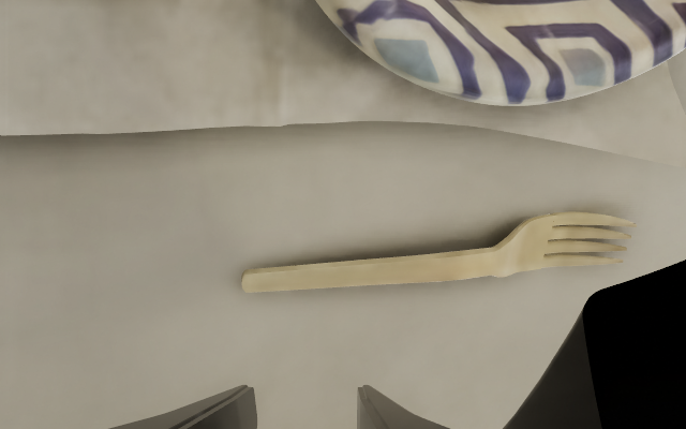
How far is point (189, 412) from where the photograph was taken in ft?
0.255

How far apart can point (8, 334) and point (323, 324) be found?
101 mm

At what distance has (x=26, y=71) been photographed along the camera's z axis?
11.8cm

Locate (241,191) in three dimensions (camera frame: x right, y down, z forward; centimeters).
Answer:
(-3.1, -0.7, 16.3)

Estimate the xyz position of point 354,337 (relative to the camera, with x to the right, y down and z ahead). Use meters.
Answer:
(0.004, 0.047, 0.208)

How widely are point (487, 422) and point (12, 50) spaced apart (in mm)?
247

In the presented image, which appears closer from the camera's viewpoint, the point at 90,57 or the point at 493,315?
the point at 90,57

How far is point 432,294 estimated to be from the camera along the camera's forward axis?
210 millimetres

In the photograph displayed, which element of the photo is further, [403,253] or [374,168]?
[403,253]

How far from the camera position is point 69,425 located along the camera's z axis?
0.613ft

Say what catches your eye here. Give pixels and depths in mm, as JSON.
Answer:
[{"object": "wooden fork", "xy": [435, 266], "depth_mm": 189}]

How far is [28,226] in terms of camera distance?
14.9 centimetres

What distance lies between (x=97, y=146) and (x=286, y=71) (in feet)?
0.180

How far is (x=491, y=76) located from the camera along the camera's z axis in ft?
0.425

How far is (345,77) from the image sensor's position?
143mm

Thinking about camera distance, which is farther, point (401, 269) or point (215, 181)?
point (401, 269)

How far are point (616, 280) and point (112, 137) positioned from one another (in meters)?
0.214

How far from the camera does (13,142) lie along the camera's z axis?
13.7cm
